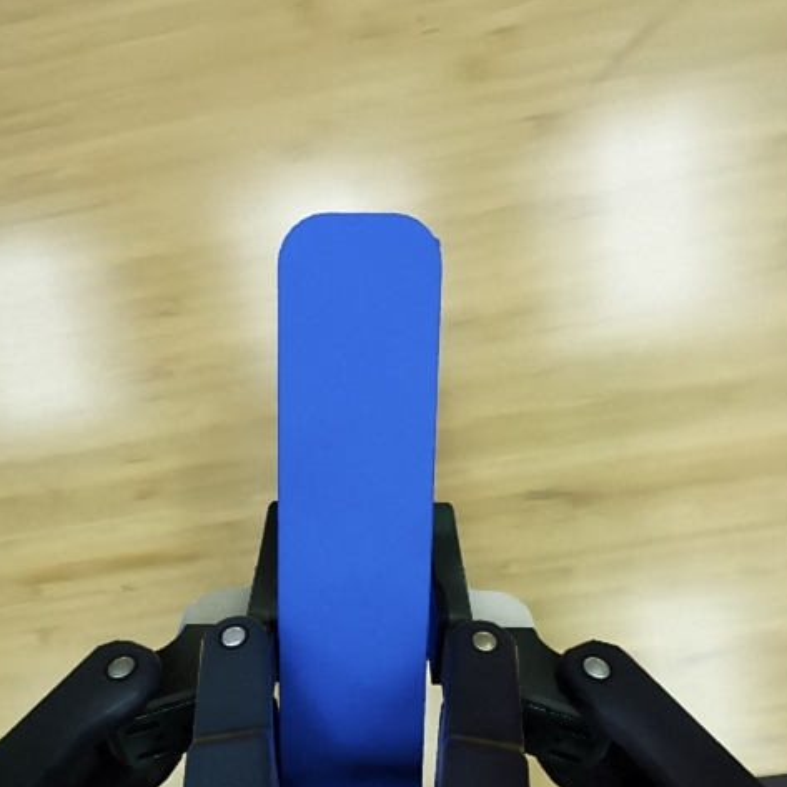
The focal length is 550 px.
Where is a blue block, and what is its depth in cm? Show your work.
Position in the image: (356, 699)
Opposite edges: (278, 520), (432, 520)
Size in pixels = 432 - 278 = 154 px
Physical size ≈ 2.8 cm
Depth = focal length × physical size / size in pixels = 550 × 2.8 / 154 = 10.0 cm
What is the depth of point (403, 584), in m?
0.10
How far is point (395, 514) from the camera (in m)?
0.10
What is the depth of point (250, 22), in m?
0.20
